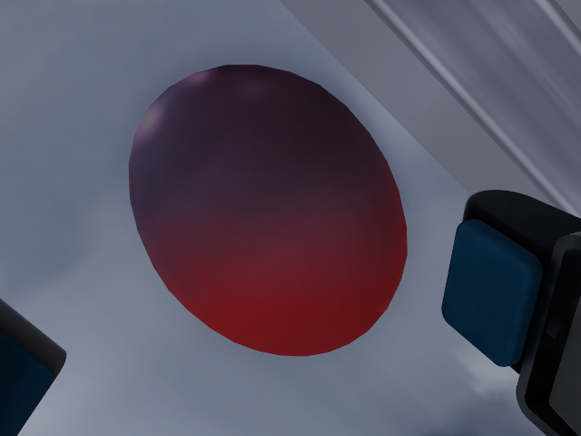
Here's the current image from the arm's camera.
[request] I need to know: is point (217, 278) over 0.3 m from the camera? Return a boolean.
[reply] false
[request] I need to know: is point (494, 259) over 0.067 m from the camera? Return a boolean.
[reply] true
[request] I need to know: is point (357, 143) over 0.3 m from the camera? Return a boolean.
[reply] false
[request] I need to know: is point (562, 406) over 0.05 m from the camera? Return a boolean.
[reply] true
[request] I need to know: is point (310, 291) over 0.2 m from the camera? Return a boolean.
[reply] false
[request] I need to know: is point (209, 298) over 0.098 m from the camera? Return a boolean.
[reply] true
